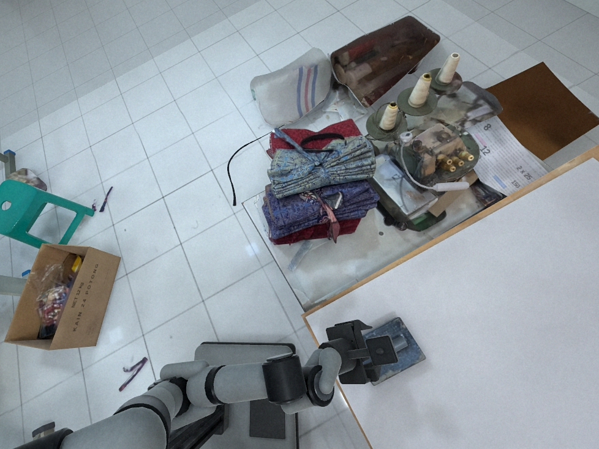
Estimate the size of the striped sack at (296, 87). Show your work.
Real size: about 55.8 cm
Edges: (257, 108), (331, 70)
Size in pixels = sqrt((331 - 257)^2 + (108 - 70)^2) = 83 px
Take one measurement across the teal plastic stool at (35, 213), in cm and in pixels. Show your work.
Real size: about 32.8 cm
Edges: (24, 243), (45, 190)
Size in pixels = sqrt((45 - 24)^2 + (243 - 190)^2) = 57 px
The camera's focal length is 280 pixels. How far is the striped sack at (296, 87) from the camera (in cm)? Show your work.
Depth = focal length * real size / size in pixels = 280 * 55.8 / 83 = 188.2 cm
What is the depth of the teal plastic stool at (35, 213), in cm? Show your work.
Depth = focal length * real size / size in pixels = 280 * 32.8 / 57 = 161.1 cm
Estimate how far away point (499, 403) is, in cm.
62.0
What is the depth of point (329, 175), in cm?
75.7
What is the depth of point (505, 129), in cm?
96.5
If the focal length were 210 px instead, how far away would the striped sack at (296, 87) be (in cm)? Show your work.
Depth = focal length * real size / size in pixels = 210 * 55.8 / 83 = 141.2 cm
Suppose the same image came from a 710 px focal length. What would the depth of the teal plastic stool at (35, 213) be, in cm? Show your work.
Depth = focal length * real size / size in pixels = 710 * 32.8 / 57 = 408.6 cm
